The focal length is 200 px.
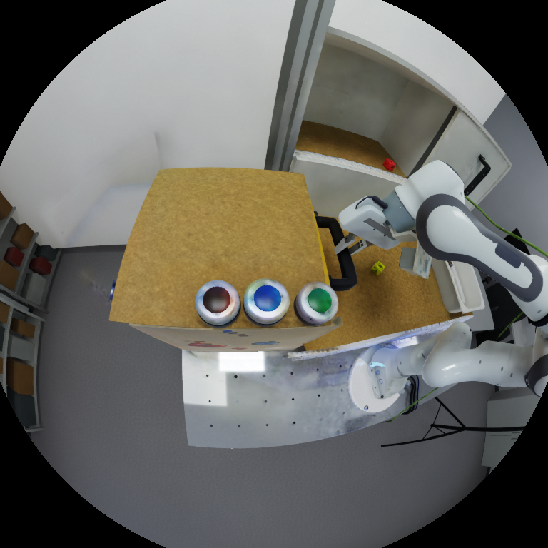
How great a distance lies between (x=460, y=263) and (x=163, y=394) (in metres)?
2.106

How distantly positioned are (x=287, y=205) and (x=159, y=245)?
0.952 ft

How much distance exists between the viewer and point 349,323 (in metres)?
0.585

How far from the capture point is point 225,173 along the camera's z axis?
46.9 centimetres

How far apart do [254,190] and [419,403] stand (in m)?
1.114

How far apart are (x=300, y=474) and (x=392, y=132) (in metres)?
2.249

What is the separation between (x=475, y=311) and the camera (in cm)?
94.1

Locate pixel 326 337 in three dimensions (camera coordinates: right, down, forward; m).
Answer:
(0.152, 0.186, 0.556)

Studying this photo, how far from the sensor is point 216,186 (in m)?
0.443

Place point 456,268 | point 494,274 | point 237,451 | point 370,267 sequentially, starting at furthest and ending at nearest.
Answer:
point 237,451, point 456,268, point 370,267, point 494,274

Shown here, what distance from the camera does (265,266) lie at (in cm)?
36.8

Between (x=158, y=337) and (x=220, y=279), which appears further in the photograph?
(x=158, y=337)

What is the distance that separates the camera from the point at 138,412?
3.465 feet

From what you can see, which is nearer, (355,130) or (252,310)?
(252,310)

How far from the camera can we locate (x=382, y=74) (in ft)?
1.444

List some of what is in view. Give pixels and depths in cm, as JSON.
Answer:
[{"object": "blue button", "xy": [252, 310], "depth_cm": 28.9}, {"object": "green button", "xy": [314, 320], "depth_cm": 30.1}, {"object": "red button", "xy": [234, 309], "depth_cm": 28.7}]

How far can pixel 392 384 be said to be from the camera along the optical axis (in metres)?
0.581

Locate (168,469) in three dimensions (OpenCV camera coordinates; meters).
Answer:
(-0.812, 1.505, 0.885)
